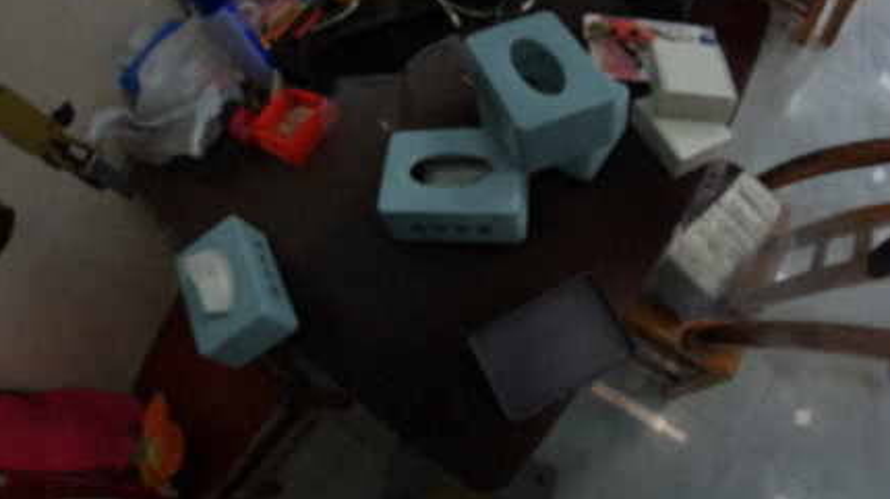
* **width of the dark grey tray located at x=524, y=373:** 108 millimeters
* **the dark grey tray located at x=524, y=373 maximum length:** 157 millimeters
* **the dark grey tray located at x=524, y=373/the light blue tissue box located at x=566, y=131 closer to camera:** the light blue tissue box
